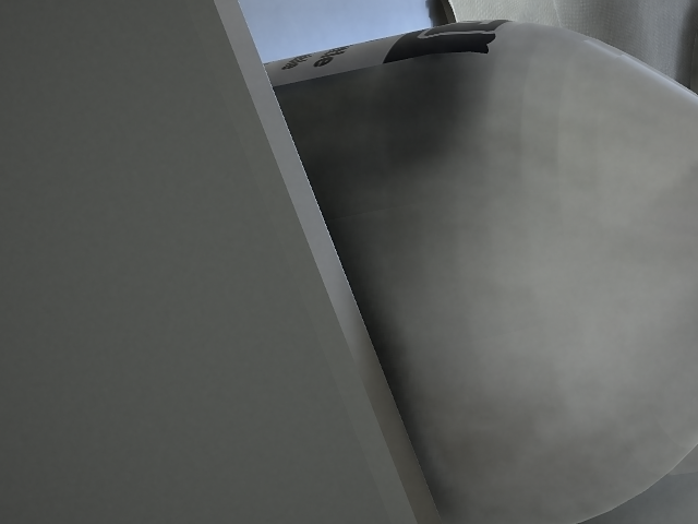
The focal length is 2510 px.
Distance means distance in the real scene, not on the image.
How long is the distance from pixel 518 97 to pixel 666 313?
4.9cm

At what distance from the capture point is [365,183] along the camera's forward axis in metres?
0.468

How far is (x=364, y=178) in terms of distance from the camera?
1.535 feet

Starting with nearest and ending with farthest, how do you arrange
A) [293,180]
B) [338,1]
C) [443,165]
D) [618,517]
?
[293,180] → [443,165] → [618,517] → [338,1]

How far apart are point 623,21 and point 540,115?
572 millimetres

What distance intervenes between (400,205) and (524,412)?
0.044 meters

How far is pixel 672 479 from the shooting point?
0.523 m

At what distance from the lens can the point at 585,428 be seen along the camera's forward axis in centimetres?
46.7

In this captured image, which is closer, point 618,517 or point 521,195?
point 521,195

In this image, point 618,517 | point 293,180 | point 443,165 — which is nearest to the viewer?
point 293,180

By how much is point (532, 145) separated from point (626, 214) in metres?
0.021

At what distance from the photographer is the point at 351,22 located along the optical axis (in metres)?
0.742

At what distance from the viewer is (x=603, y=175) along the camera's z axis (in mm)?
463

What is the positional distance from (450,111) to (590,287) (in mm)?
42

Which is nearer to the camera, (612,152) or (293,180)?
(293,180)

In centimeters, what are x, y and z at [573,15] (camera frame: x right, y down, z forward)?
(8.6, -9.4, 96.0)

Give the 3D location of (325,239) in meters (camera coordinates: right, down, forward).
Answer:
(-0.004, -0.004, 0.444)

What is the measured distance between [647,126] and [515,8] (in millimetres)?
419

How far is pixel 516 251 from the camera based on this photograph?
0.457 meters

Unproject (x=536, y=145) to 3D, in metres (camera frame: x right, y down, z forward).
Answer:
(0.035, -0.021, 0.463)

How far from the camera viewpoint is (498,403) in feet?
1.516

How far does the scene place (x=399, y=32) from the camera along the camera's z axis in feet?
2.560

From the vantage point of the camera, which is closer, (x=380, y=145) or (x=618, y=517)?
(x=380, y=145)
